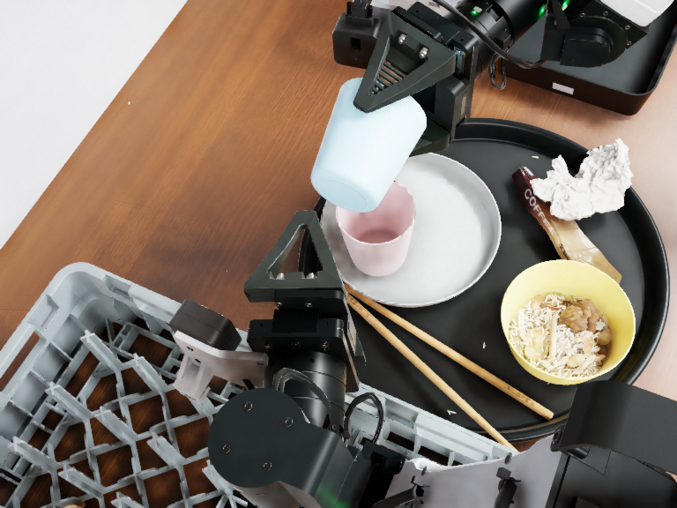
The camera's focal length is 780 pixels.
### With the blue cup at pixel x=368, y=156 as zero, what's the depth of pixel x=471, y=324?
roughly 18.2 cm

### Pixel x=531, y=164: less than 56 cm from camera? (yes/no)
no

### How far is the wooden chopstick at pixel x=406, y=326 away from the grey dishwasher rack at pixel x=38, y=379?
roughly 35.8 cm

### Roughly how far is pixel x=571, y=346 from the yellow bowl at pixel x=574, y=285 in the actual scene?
roughly 6.4 cm

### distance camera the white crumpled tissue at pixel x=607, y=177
roughly 80.1 cm

